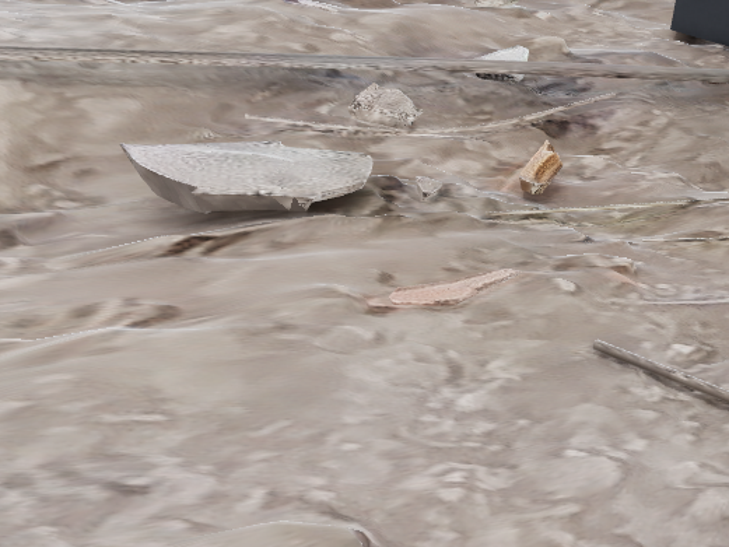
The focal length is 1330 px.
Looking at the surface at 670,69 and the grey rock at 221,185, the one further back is the surface at 670,69.
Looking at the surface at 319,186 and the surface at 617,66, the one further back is the surface at 617,66.
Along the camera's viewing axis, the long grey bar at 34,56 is 116 centimetres out.
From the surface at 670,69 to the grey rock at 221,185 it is 43 centimetres.
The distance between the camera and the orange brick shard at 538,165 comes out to 107 centimetres.
